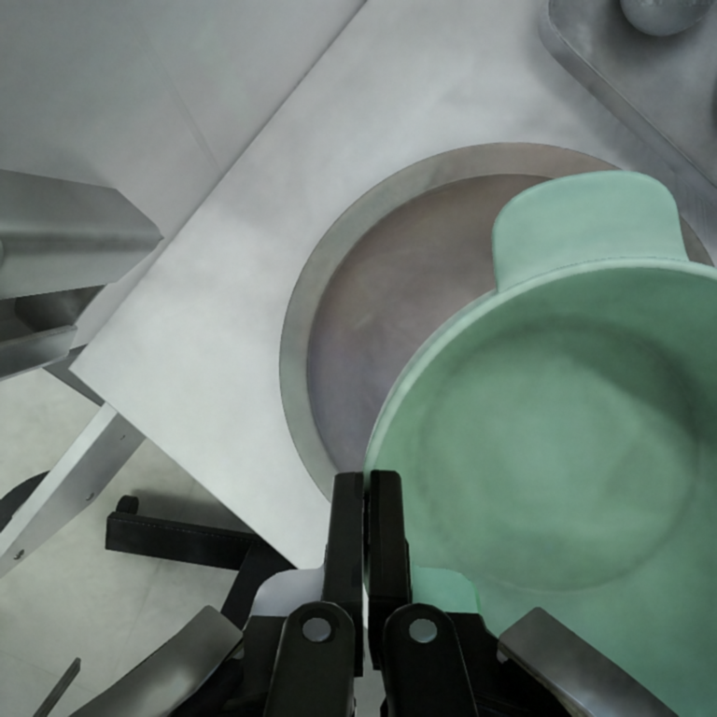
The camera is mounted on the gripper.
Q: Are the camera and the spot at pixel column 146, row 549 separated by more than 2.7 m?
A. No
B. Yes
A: A. No
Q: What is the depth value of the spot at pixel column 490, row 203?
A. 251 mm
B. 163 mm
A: A. 251 mm
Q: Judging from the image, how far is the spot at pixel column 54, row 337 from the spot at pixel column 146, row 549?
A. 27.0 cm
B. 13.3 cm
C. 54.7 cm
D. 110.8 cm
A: D. 110.8 cm
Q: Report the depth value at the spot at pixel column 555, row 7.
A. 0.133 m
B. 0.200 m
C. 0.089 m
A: B. 0.200 m
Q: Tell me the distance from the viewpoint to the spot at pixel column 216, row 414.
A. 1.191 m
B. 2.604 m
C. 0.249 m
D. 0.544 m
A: C. 0.249 m
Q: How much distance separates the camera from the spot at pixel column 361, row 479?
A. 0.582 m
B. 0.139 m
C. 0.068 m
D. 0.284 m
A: B. 0.139 m
